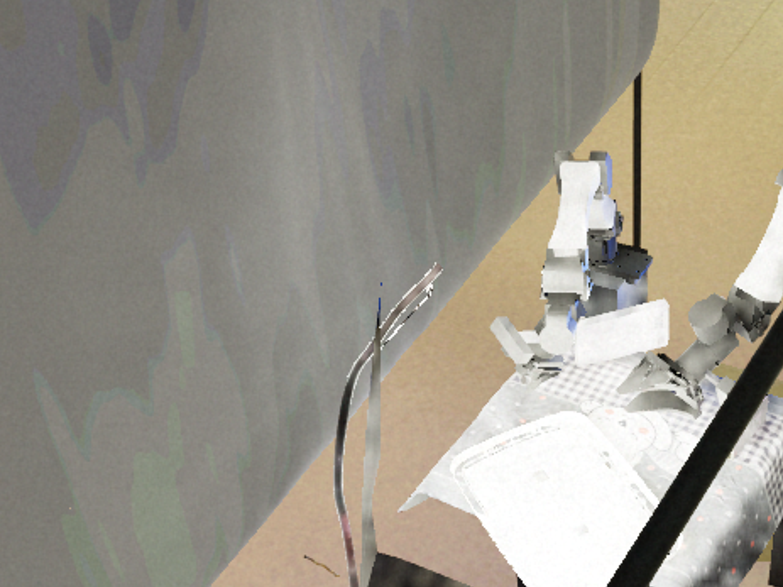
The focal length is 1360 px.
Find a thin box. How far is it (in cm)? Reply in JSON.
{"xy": [616, 335], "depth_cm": 255.0}
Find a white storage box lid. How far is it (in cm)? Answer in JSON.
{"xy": [565, 493], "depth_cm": 237.2}
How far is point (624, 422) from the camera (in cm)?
247.3
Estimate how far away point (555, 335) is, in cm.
227.8
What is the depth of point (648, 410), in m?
2.371
